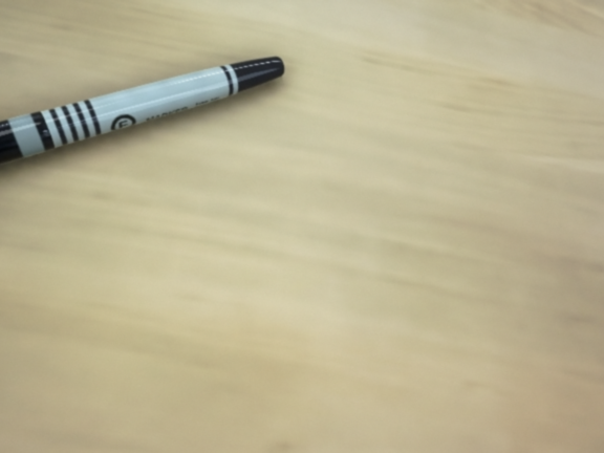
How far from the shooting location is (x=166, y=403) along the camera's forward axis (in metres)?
0.143

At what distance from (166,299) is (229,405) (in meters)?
0.036

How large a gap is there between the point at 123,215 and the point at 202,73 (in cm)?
5.7

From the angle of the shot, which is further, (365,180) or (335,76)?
(335,76)

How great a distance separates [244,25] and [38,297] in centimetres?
13.1

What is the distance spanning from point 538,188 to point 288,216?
0.102 metres

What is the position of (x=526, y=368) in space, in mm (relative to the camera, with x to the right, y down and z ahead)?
(73, 46, 171)

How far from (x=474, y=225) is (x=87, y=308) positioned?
0.134 meters

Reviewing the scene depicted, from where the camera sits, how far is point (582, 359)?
177 mm

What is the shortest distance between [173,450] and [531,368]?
11.4 centimetres

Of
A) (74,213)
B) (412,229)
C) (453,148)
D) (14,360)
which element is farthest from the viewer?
(453,148)

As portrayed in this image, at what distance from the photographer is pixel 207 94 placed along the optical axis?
18.3 centimetres

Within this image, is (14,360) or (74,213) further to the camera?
(74,213)

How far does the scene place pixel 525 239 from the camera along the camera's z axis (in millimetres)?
195

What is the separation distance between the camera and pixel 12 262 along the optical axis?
0.494 feet

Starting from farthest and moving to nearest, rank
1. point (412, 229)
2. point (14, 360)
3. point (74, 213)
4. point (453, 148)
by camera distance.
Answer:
point (453, 148)
point (412, 229)
point (74, 213)
point (14, 360)

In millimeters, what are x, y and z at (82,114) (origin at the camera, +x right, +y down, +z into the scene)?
(-69, -35, 165)

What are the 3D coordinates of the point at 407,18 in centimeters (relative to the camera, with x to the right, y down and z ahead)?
(4.7, -9.3, 23.6)

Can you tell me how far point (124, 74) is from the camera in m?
0.189

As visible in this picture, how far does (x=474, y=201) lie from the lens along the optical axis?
198mm

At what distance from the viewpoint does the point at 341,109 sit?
0.204 m

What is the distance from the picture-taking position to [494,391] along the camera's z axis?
0.165 m

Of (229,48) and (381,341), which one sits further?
(229,48)
